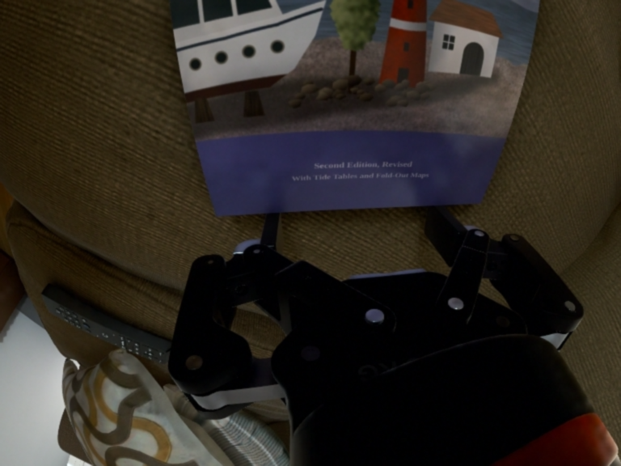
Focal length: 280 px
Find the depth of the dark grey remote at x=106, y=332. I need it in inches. 9.6 inches
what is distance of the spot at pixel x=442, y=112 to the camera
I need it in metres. 0.107 metres
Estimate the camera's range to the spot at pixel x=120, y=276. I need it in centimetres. 24.7 centimetres
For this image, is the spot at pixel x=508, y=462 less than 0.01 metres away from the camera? No
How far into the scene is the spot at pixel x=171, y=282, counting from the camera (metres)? 0.252 metres
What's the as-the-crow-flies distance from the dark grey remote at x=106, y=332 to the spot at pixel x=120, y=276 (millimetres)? 71 millimetres
